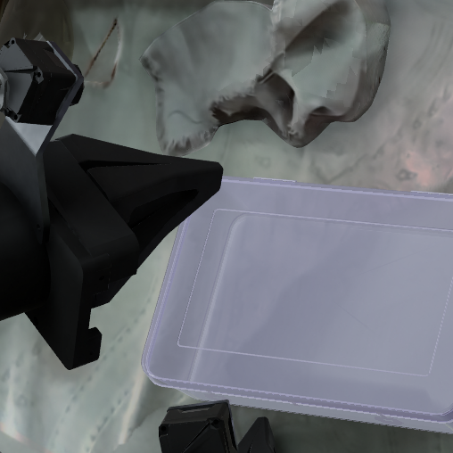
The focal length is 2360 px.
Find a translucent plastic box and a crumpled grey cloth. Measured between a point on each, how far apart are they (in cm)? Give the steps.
Translucent plastic box: pixel (299, 318), depth ≈ 103.7 cm
Crumpled grey cloth: pixel (195, 63), depth ≈ 112.7 cm
Offset across the image ≈ 13.2 cm
Depth offset = 112.7 - 103.7 = 9.0 cm
Distance = √(offset across the image² + depth offset²) = √(13.2² + 9.0²) = 16.0 cm
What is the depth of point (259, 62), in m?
1.091
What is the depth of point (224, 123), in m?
1.139
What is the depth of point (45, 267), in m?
0.978
